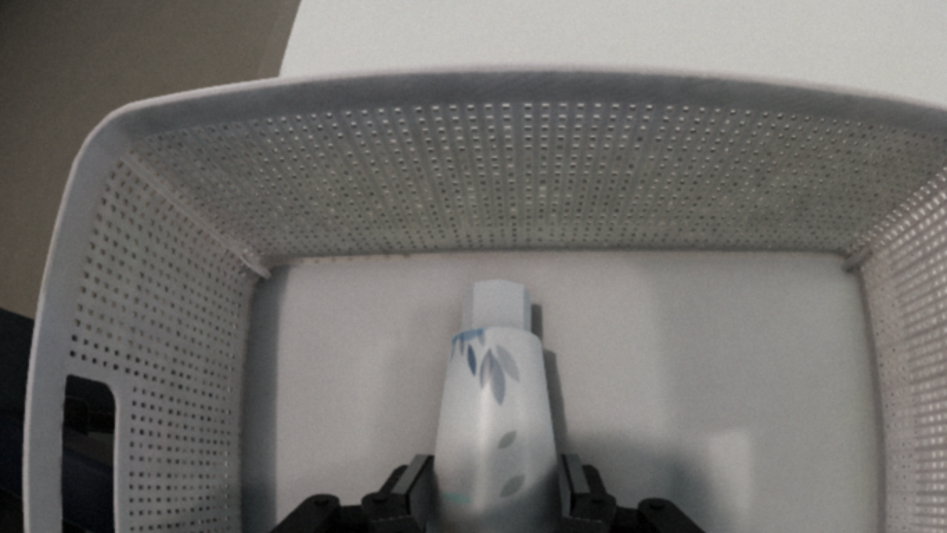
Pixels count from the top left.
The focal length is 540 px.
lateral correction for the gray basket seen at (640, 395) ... Right.
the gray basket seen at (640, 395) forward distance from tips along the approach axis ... 3.4 centimetres.
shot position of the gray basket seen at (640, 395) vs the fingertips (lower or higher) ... Higher.
